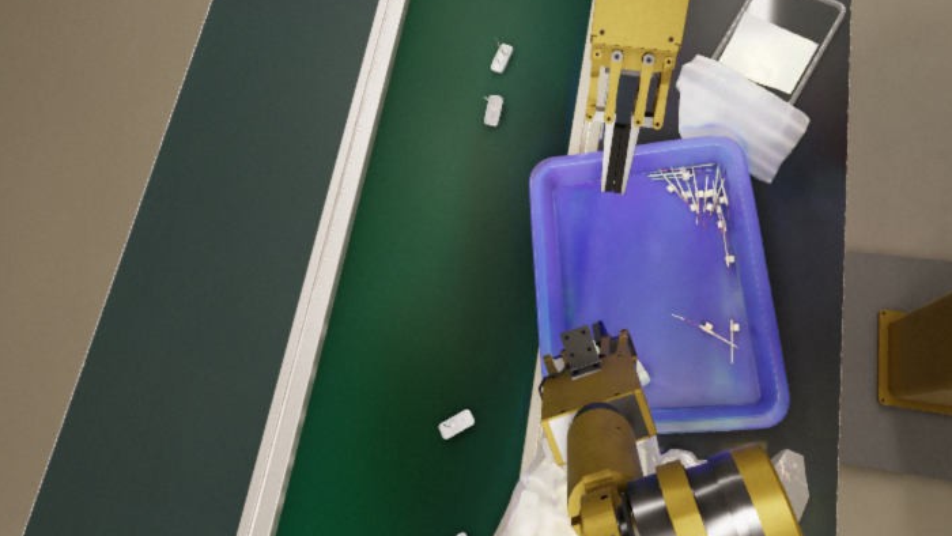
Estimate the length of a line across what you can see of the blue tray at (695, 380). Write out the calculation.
Actual size ~ 26.6 cm
Edge pixels: (537, 309), (768, 277)
Size in pixels = sqrt((768 - 537)**2 + (309 - 277)**2) = 233 px
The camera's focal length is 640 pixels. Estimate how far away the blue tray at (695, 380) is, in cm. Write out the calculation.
Depth = focal length * actual size / size in pixels = 640 * 26.6 / 233 = 73.1 cm
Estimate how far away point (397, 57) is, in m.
0.97
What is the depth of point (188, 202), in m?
0.95
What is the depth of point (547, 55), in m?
0.92
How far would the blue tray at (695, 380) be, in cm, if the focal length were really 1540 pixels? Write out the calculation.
Depth = focal length * actual size / size in pixels = 1540 * 26.6 / 233 = 175.8 cm
